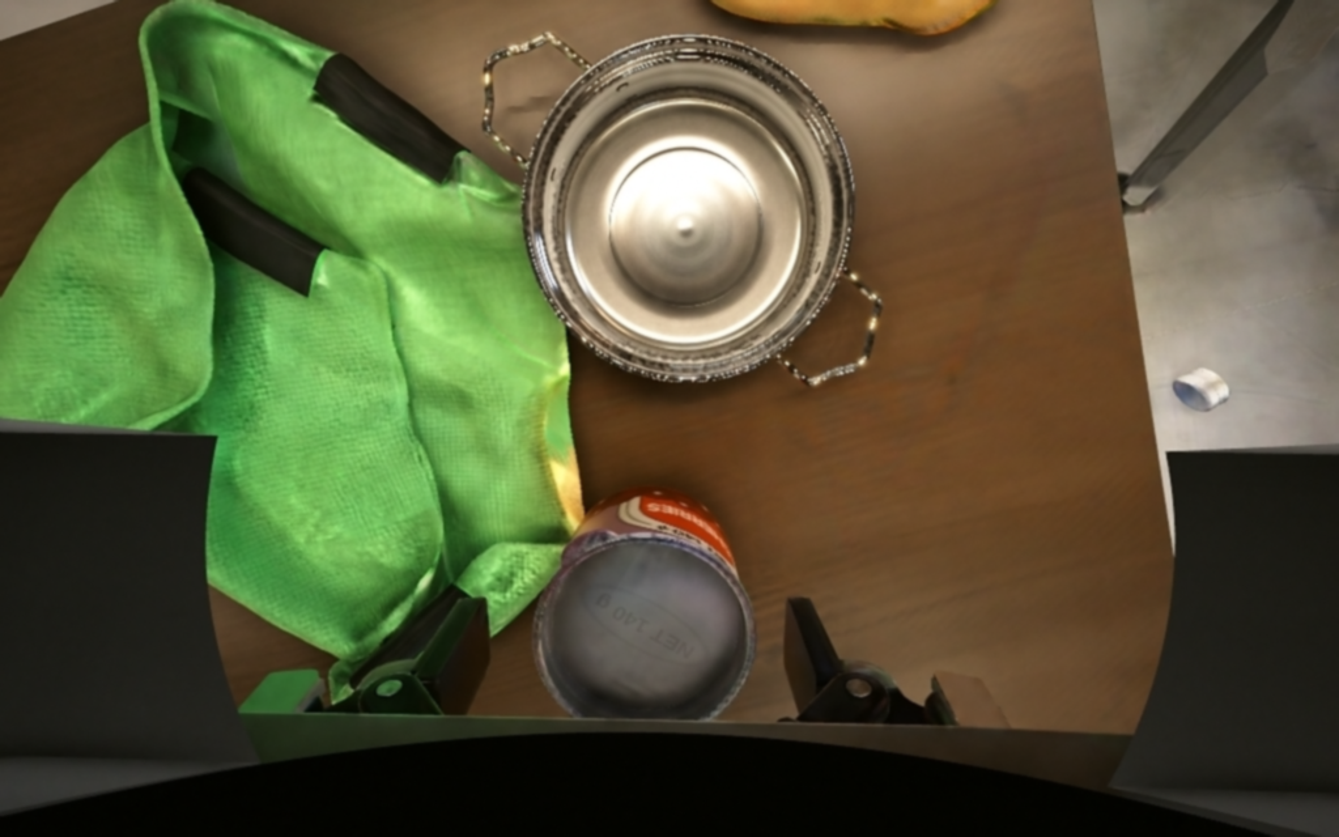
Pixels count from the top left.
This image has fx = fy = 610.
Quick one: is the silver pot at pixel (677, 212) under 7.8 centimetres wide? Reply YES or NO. NO
